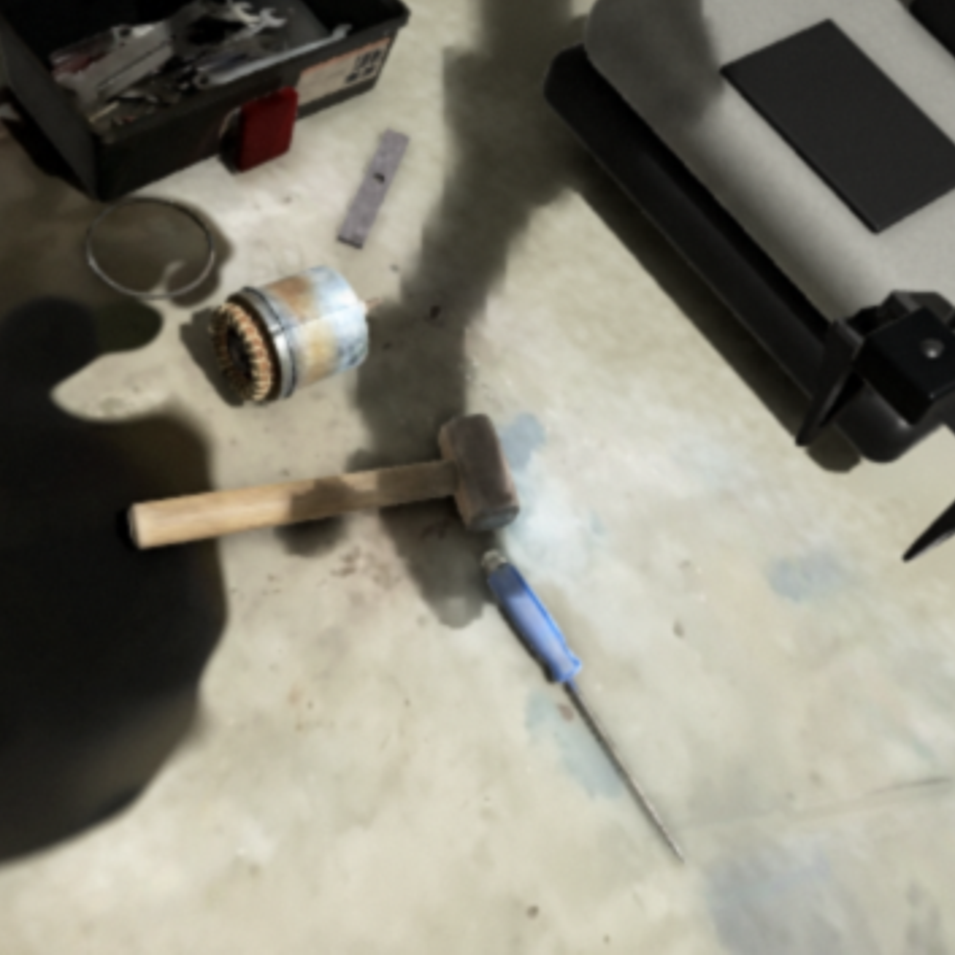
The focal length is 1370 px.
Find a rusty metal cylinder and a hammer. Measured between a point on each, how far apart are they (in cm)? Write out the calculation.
Rusty metal cylinder: pixel (255, 339), depth ≈ 104.6 cm
Hammer: pixel (242, 509), depth ≈ 102.8 cm
Difference in the image plane ≈ 12.9 cm
Depth difference = 104.6 - 102.8 = 1.8 cm
Distance = sqrt(difference in the image plane^2 + depth difference^2) = sqrt(12.9^2 + 1.8^2) = 13.0 cm
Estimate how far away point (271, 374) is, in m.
1.064
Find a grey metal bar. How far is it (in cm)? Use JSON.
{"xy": [371, 198], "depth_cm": 124.7}
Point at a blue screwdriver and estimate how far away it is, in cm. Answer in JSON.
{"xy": [496, 566], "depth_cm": 107.3}
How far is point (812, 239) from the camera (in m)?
1.134
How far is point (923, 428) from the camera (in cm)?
116.0
